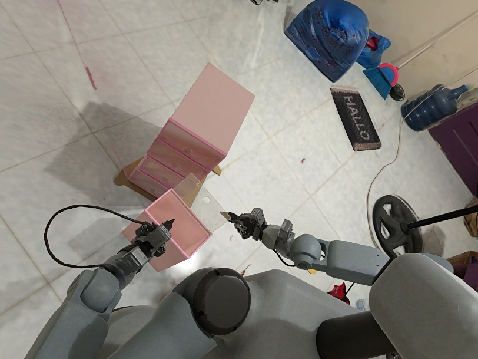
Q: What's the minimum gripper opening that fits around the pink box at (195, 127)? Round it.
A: About 0.2 m.
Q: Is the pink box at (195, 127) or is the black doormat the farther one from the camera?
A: The black doormat.
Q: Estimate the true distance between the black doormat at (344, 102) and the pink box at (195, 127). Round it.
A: About 1.6 m.
